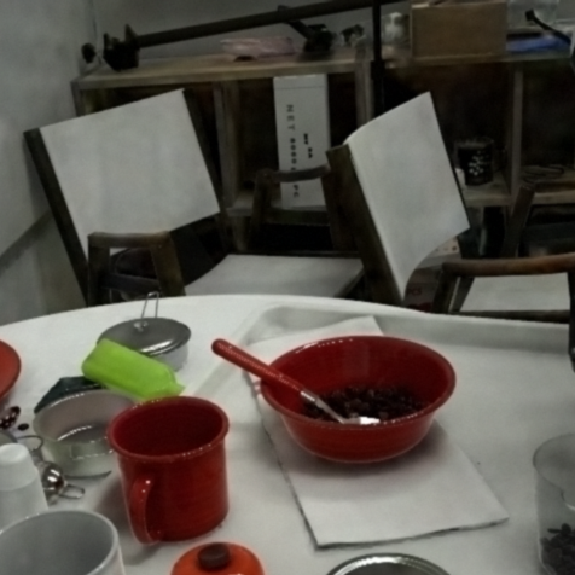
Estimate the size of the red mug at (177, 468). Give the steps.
Actual size ≈ 11.4 cm
Opposite edges: (159, 398), (196, 538)
Size in pixels = sqrt((196 - 159)^2 + (538 - 398)^2) = 145 px
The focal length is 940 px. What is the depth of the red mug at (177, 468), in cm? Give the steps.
Depth = focal length * actual size / size in pixels = 940 * 11.4 / 145 = 73.9 cm
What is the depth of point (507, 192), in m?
2.29
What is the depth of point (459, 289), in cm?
239.0
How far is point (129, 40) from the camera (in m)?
2.28
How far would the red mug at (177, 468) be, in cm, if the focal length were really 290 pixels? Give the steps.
Depth = focal length * actual size / size in pixels = 290 * 11.4 / 145 = 22.8 cm
